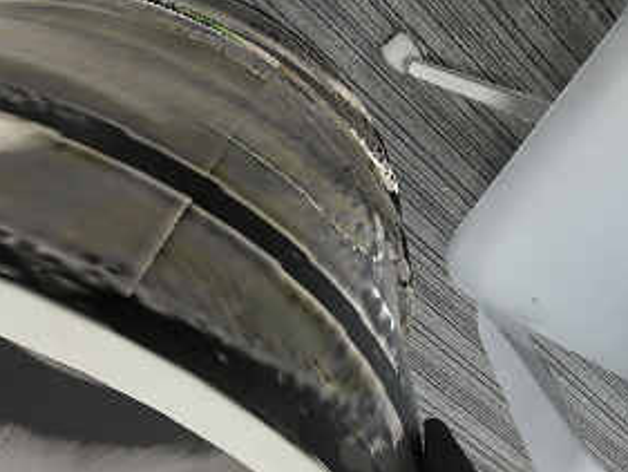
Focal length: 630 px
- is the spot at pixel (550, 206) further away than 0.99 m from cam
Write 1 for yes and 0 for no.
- 0
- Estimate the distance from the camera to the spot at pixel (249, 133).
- 0.110 m
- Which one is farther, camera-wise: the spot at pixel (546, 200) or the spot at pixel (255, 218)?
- the spot at pixel (546, 200)
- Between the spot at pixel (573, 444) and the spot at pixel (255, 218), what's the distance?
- 0.517 m
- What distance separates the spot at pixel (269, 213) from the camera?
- 0.087 m
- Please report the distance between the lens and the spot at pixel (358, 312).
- 0.091 m
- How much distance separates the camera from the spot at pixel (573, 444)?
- 0.510 m
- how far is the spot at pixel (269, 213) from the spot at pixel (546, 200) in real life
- 0.521 m
